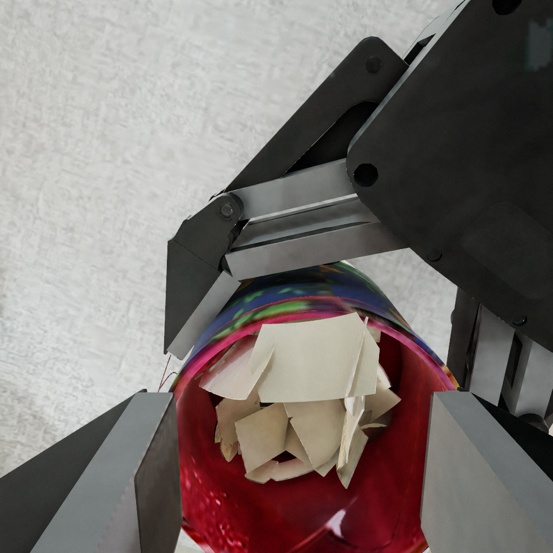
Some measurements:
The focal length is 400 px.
What's the range from the camera to the spot at <254, 304>, in centimetres?
Answer:
10.4 cm
Is the spot at <496, 306> set back farther from the camera than the spot at <514, 422>? (Y/N)
Answer:
Y
Is the spot at <170, 340> more remote from the camera than the spot at <471, 398>? (Y/N)
Answer:
Y
